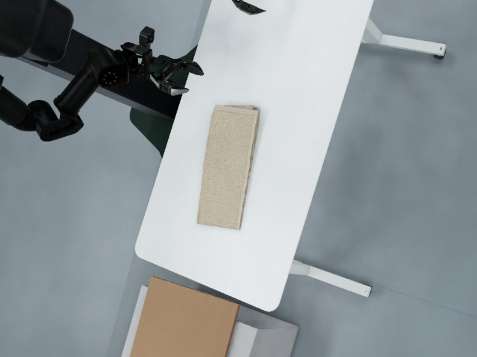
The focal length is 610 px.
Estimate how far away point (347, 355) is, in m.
2.51
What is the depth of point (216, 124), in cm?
197.1
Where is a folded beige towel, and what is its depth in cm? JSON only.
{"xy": [216, 201], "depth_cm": 195.8}
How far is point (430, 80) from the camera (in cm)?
251.6
